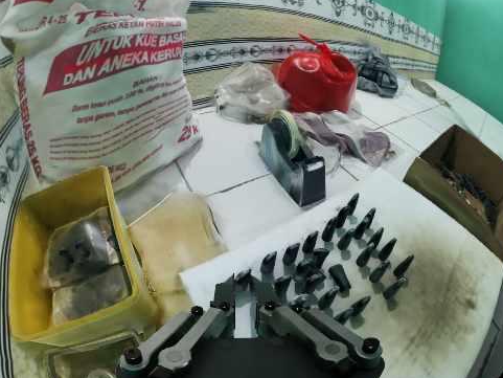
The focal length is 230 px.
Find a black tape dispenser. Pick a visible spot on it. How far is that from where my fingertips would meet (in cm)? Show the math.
Where the fingertips would meet: at (241, 275), depth ≈ 16.7 cm
Black tape dispenser: at (288, 169), depth ≈ 39.2 cm
Ahead = object depth - fingertip depth = 39.2 - 16.7 = 22.5 cm
Right of the fingertips ≈ 9.1 cm
Down from the fingertips ≈ -8.6 cm
Straight-line distance = sqrt(ahead^2 + right^2 + down^2) = sqrt(22.5^2 + 9.1^2 + (-8.6)^2) = 25.7 cm
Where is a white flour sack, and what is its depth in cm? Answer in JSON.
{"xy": [133, 25], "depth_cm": 24.6}
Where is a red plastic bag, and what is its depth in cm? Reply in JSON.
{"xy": [305, 70], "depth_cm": 59.2}
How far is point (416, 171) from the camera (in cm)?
29.2
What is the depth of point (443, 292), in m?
0.132
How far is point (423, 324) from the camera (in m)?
0.116
